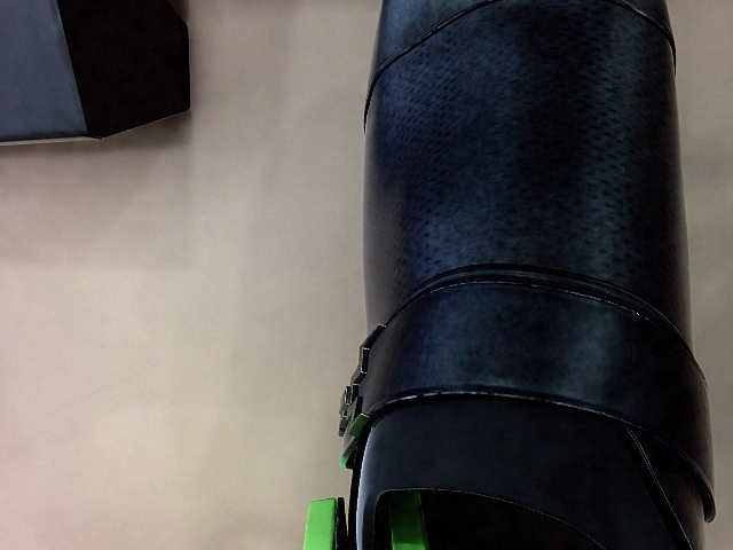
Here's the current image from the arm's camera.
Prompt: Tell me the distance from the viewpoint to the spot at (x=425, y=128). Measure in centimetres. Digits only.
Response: 14

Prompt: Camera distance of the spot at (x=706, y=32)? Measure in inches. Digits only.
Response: 8

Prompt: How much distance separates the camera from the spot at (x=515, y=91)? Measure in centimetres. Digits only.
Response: 13

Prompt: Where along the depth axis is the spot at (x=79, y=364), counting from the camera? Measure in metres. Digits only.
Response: 0.33

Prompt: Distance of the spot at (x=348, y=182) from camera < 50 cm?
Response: Yep.

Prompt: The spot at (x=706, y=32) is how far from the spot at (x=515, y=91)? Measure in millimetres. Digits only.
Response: 129

